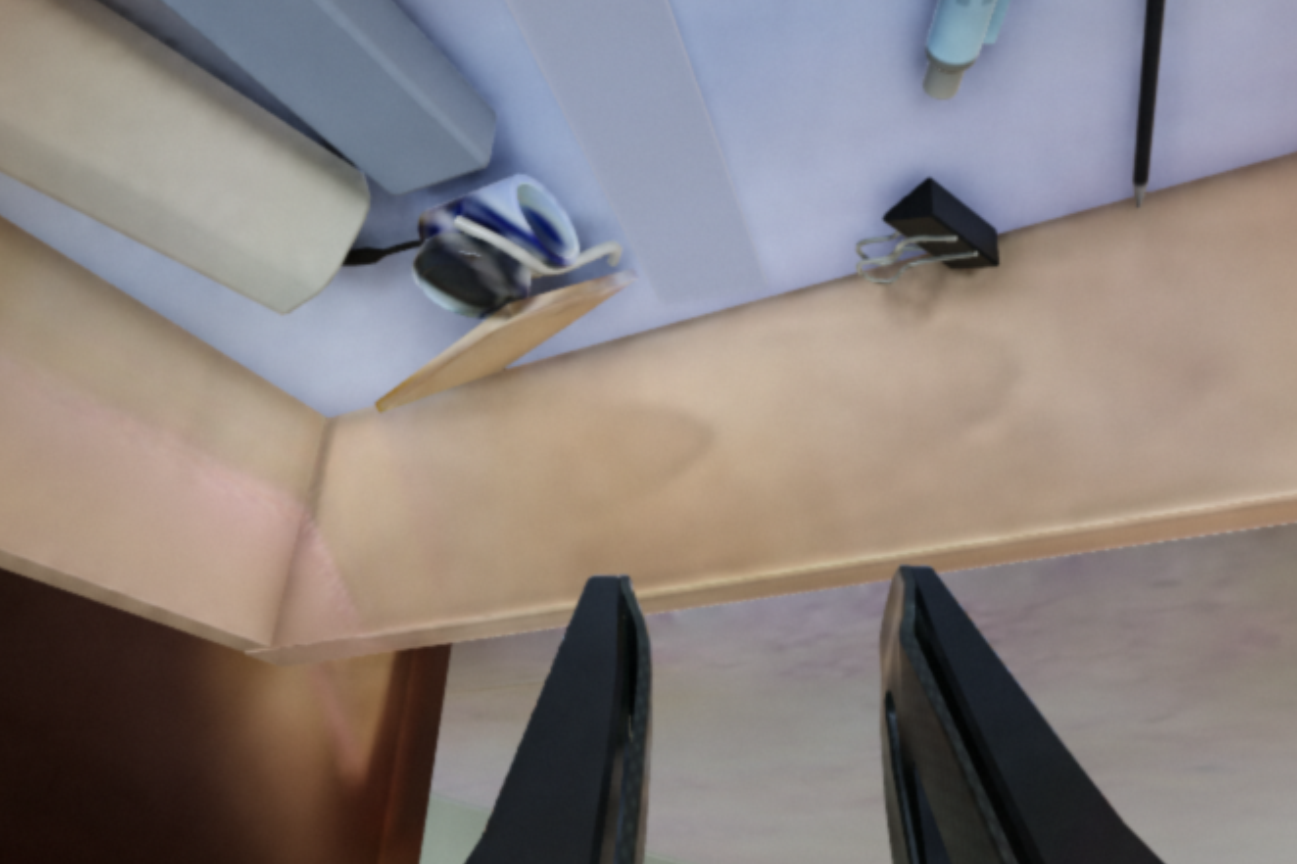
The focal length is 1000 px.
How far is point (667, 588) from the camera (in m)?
0.232
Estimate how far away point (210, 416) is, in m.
0.282
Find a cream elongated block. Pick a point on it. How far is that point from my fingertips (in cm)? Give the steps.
Where the fingertips would meet: at (766, 627), depth ≈ 10.5 cm
Cream elongated block: at (275, 222), depth ≈ 19.3 cm
Forward = object depth − fingertip depth = 19.3 − 10.5 = 8.8 cm
Right of the fingertips ≈ -8.6 cm
Down from the fingertips ≈ -5.6 cm
Straight-line distance = √(forward² + right² + down²) = √(8.8² + (-8.6)² + (-5.6)²) = 13.5 cm
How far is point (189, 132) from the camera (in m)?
0.181
